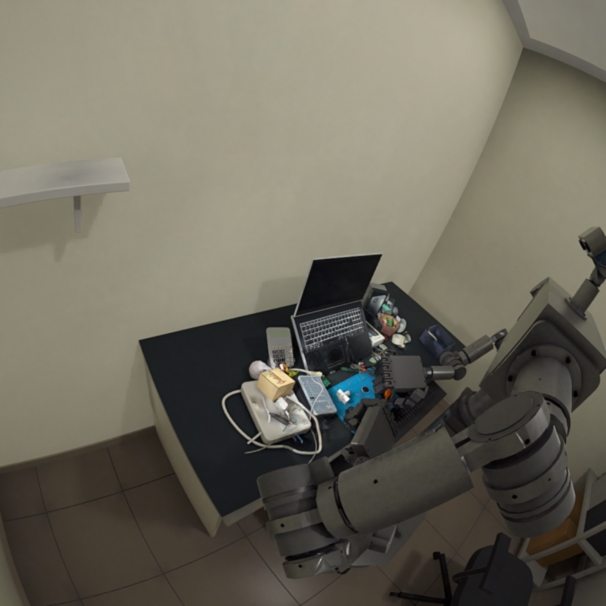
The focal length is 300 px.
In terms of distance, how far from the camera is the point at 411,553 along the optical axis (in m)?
1.174

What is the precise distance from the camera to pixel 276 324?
125.6 cm

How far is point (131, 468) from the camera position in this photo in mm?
1171

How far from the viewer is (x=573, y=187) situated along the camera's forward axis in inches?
45.97

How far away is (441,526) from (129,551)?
1.720m

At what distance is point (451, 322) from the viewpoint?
6.667 ft

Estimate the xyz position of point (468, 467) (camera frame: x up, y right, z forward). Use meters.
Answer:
(-0.158, 0.159, 0.225)

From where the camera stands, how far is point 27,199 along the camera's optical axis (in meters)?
0.338

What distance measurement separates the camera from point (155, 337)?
3.263 ft

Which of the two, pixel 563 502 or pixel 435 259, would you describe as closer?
pixel 563 502

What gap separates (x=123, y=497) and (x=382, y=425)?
129.8 centimetres

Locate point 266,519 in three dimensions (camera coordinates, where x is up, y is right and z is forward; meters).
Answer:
(-1.076, -0.181, 1.201)

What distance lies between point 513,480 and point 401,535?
3.555ft

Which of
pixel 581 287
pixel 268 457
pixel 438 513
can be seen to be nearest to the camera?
pixel 581 287

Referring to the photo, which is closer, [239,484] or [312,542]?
[312,542]

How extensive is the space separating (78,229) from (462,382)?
2.406 meters

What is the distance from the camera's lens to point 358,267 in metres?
1.113
